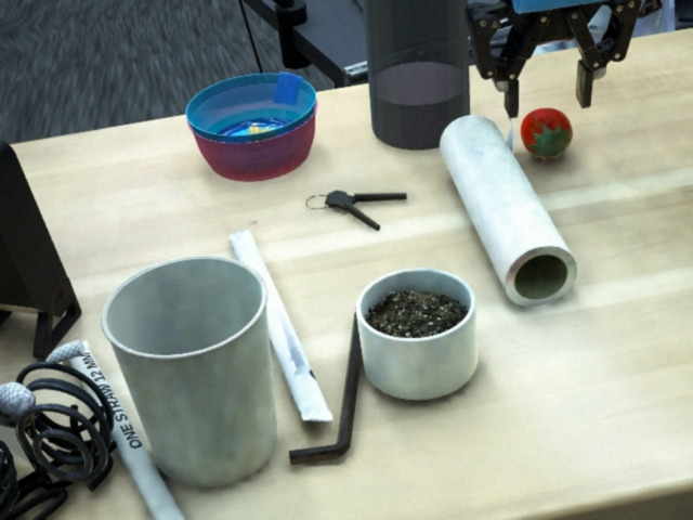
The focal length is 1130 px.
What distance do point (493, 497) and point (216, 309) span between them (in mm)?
212

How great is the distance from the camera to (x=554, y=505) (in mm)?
674

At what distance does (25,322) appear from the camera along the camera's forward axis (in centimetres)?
88.0

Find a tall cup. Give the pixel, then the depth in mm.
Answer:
(220,387), 662 mm

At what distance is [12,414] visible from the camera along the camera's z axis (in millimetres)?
685

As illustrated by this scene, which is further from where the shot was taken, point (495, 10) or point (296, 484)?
point (495, 10)

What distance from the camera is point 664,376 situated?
755mm

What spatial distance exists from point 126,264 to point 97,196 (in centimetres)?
12.1

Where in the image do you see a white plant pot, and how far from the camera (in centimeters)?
(403,328), 75.9 centimeters

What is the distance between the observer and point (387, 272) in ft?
2.900

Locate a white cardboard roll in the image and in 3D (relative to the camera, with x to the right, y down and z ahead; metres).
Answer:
(518,236), at (0.123, -0.017, 0.816)

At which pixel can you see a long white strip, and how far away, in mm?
[243,248], 908 mm

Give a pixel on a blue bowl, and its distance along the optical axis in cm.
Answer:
(211, 113), 106.5 cm

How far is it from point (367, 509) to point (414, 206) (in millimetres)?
337

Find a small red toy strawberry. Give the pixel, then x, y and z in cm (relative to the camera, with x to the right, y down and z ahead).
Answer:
(545, 139), at (17.0, -10.3, 97.2)

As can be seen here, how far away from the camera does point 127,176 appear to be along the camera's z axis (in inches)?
41.36

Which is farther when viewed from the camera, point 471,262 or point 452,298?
point 471,262

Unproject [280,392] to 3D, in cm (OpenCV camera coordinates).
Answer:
(-4.5, 9.1, 78.2)

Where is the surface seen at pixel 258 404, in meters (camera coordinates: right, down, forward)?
(-0.054, 0.088, 0.693)

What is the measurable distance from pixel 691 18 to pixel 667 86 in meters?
0.529

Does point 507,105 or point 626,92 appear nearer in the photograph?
point 507,105

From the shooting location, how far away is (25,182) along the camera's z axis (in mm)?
793

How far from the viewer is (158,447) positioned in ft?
2.311
